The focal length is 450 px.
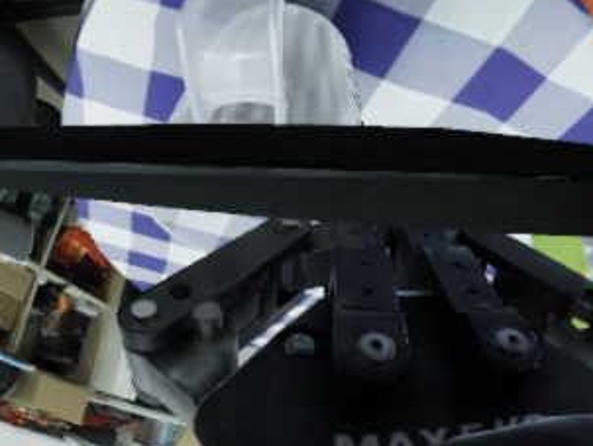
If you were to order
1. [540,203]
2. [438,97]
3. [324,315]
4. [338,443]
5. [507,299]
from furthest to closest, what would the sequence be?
1. [438,97]
2. [507,299]
3. [324,315]
4. [338,443]
5. [540,203]

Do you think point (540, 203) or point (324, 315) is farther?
point (324, 315)

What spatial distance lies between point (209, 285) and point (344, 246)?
3.2 centimetres

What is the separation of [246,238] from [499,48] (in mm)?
169

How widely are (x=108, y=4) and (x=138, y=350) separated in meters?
0.183

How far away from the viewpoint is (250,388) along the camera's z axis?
0.074 meters

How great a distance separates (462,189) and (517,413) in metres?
0.065

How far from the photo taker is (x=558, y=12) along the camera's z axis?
172 mm

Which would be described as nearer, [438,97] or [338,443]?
[338,443]

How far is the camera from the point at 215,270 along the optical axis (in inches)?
3.90

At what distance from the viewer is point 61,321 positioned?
5.033 ft

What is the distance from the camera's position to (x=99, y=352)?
1550mm

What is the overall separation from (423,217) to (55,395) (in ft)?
5.249

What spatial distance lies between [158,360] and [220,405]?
20mm

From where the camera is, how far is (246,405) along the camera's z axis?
71 mm

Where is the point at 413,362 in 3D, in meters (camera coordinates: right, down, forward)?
(0.022, 0.027, 0.081)

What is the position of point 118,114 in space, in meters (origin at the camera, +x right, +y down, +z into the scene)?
(-0.114, -0.068, 0.266)

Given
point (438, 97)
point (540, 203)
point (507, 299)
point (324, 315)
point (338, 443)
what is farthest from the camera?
point (438, 97)

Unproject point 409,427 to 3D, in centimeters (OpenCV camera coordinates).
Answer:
(1.9, 3.4, 6.9)

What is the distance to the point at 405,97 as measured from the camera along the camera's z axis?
0.766 feet

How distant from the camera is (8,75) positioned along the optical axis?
60.0 cm

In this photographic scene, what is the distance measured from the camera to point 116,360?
4.962 ft
